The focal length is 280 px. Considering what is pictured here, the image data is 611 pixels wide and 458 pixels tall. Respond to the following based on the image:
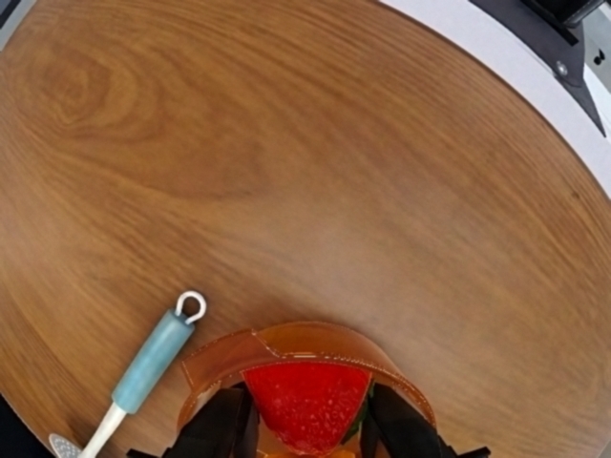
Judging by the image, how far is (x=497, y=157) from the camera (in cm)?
10.5

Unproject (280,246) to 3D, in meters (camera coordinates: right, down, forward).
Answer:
(-0.010, 0.007, 0.105)

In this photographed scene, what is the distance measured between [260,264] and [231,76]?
0.268ft

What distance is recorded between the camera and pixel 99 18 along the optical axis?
0.109 metres

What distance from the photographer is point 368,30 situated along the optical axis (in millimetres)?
106

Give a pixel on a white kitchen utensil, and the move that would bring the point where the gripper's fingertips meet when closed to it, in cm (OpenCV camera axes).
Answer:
(159, 358), offset (-5.9, -1.5, 0.5)

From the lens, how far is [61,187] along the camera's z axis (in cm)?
10.7

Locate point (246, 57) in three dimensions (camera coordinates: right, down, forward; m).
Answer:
(-0.026, -0.077, 0.107)

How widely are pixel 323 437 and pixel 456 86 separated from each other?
5.79 inches

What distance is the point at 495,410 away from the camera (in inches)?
4.04

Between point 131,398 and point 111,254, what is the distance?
0.065 metres

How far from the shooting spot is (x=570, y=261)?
4.07 inches

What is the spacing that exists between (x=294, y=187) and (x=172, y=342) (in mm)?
77

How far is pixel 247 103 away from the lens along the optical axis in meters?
0.107

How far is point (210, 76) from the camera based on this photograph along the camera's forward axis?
0.351 ft
